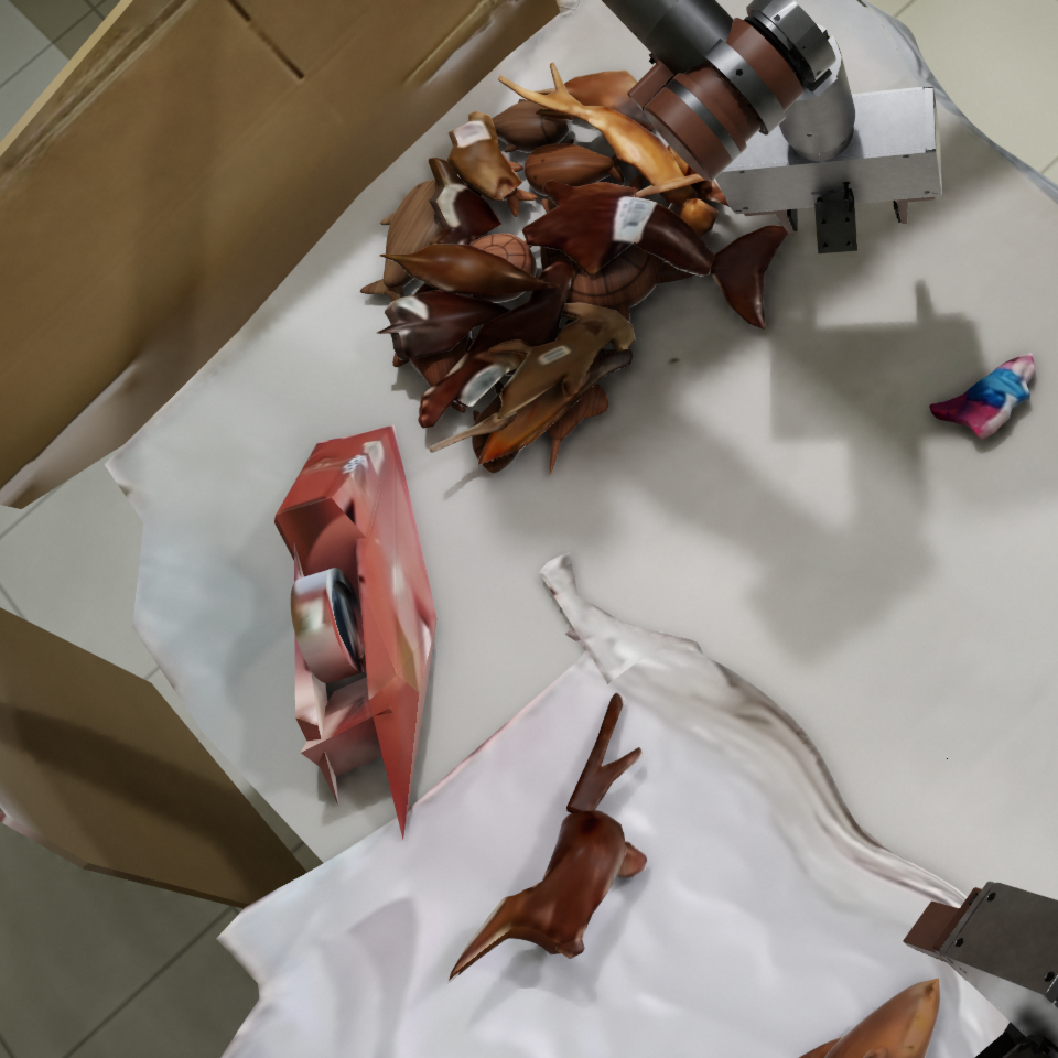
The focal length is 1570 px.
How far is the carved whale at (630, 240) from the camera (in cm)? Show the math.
Actual size ~ 18.3 cm
Opposite edges: (540, 217), (764, 275)
Size in the image = sqrt((764 - 540)**2 + (275 - 217)**2) = 231 px
Depth = focal length * actual size / size in the image = 1570 * 18.3 / 231 = 124.4 cm
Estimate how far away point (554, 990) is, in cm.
107.1
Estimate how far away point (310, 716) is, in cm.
110.7
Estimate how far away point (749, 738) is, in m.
1.105
